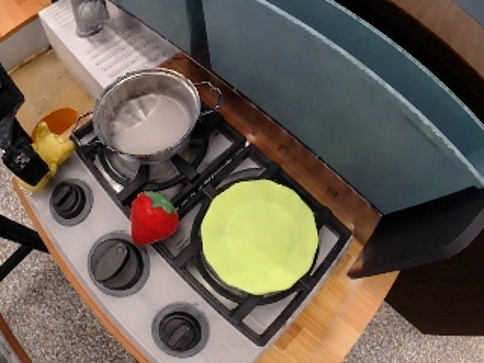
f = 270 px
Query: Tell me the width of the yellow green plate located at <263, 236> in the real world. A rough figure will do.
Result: 10 cm wide.
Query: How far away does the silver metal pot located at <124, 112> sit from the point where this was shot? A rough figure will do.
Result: It's 26 cm away.
